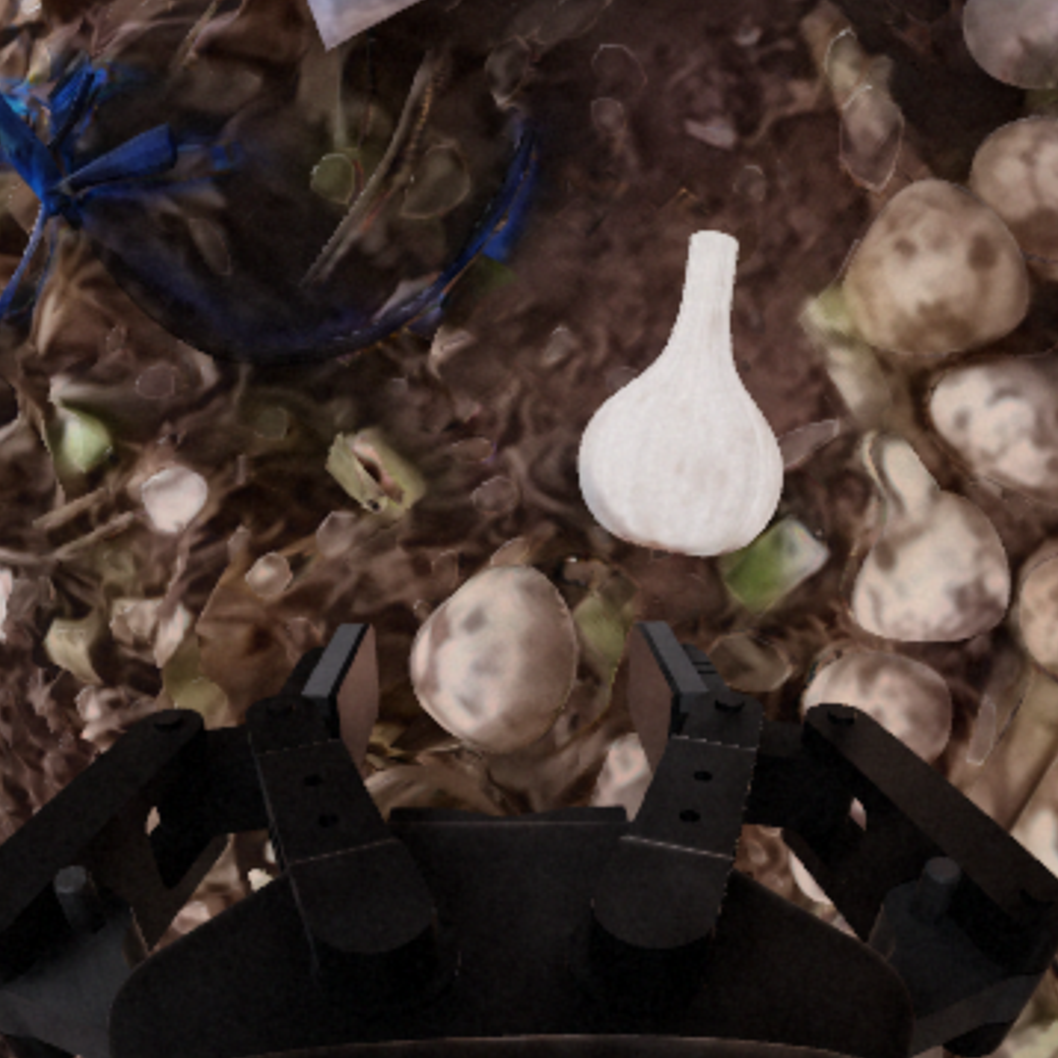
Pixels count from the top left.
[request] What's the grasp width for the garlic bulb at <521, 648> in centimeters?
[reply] 4.0 cm
